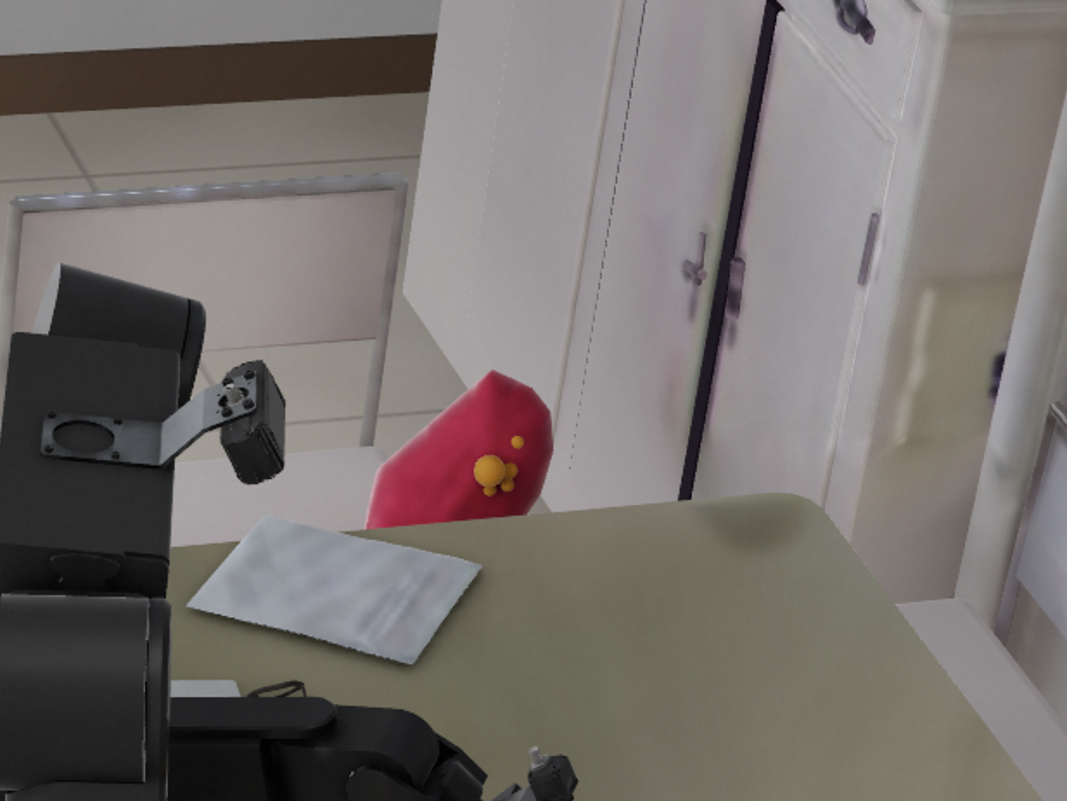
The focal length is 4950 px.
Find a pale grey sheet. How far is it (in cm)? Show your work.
Location: (275, 582)
Edges: (224, 558), (445, 614)
Span in the image = √((445 - 224)² + (614 - 558)²) = 228 px
True span ≈ 18.8 cm
Depth = focal length · true span / span in the image = 4950 · 18.8 / 228 = 408.2 cm
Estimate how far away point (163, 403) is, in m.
3.21
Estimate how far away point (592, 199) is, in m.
5.40
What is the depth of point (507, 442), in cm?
436.4
